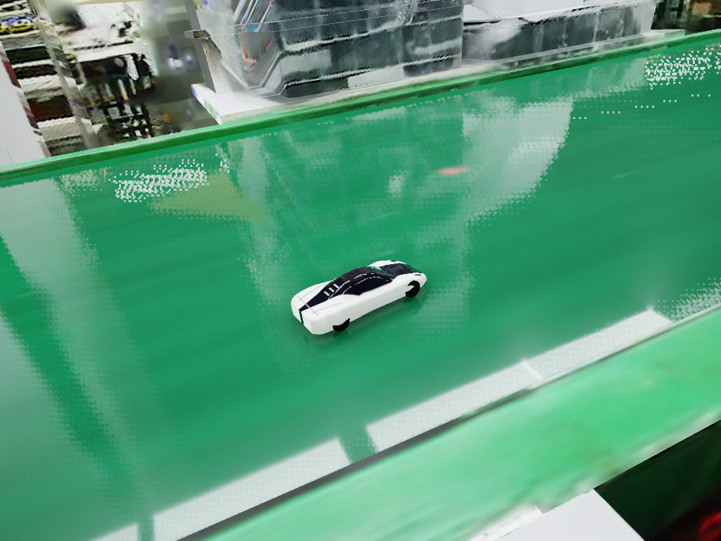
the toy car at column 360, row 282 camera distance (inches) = 9
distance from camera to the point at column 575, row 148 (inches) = 18
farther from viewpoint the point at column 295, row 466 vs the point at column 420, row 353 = point at column 420, row 353
